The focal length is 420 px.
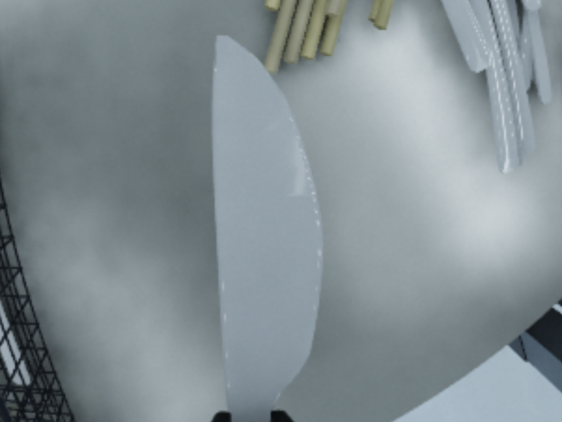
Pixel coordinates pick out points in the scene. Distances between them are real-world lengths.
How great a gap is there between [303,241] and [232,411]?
42mm

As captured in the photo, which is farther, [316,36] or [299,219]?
[316,36]

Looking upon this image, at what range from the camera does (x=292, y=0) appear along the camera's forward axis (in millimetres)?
142

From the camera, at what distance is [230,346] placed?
3.21 inches

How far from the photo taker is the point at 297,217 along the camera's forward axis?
0.076 meters

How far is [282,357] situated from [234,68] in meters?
0.057

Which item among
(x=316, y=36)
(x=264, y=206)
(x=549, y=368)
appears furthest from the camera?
(x=549, y=368)

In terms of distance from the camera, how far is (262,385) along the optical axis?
0.281 ft

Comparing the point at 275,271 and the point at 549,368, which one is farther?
the point at 549,368

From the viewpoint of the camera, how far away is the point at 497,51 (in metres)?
0.146

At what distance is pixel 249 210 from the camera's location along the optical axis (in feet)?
0.246

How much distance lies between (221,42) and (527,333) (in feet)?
1.669

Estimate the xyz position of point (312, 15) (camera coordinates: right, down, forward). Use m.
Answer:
(0.013, -0.072, 0.146)

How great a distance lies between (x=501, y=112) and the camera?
0.153m

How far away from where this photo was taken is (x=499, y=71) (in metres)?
0.148

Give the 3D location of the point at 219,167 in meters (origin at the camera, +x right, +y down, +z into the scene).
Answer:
(-0.011, -0.007, 0.072)
